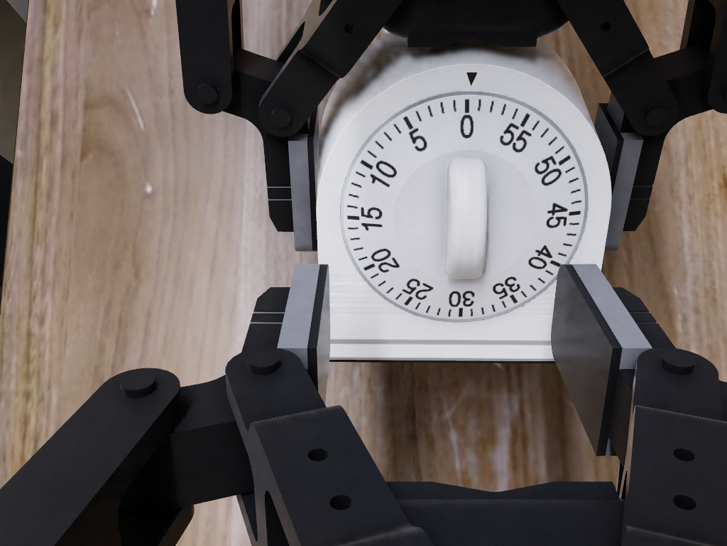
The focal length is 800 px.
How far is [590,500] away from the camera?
100mm

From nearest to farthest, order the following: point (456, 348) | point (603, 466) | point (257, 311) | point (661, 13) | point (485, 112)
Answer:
point (257, 311) < point (485, 112) < point (456, 348) < point (603, 466) < point (661, 13)

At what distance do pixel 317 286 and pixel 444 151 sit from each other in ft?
0.21

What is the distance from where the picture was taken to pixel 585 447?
0.35 m

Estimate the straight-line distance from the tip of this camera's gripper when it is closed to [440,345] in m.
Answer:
0.06

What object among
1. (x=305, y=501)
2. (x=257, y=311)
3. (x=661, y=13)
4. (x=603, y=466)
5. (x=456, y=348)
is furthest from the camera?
(x=661, y=13)

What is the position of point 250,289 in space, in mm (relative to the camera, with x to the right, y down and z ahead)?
(-52, 8, 365)

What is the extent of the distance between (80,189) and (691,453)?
33.1 centimetres

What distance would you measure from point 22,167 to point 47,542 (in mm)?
321

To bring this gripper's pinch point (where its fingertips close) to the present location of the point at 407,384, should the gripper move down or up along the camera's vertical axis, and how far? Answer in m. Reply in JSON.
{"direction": "down", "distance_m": 0.041}

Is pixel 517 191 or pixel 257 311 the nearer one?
pixel 257 311

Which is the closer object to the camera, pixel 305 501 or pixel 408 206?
pixel 305 501

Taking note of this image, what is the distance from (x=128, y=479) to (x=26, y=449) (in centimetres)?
27.7

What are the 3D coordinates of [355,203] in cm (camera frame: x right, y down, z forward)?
(-0.2, -1.8, 20.8)

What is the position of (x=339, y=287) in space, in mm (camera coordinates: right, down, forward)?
(-7, 4, 221)

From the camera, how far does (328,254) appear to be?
21.6 cm

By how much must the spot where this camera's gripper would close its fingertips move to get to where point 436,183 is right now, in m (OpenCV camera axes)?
(0.002, -0.031, 0.036)

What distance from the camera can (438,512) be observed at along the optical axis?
97 millimetres

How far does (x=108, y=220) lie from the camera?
0.37 meters

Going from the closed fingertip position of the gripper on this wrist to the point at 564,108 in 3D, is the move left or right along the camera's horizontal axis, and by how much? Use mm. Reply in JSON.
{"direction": "right", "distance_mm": 33}

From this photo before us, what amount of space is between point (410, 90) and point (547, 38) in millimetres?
216

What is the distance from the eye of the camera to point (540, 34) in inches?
7.57

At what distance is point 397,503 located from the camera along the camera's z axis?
0.09 metres

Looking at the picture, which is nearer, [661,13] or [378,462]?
[378,462]

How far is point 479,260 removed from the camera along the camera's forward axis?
0.20 meters

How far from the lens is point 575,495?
10.1 centimetres
